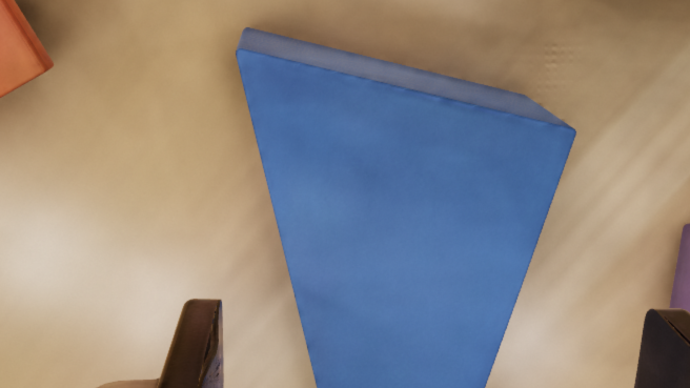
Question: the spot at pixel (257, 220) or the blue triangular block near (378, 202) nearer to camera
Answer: blue triangular block near (378, 202)

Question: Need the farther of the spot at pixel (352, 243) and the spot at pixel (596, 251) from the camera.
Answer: spot at pixel (596, 251)

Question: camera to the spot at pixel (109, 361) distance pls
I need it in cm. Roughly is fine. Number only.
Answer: 23

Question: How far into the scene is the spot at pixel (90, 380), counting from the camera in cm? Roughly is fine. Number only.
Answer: 23

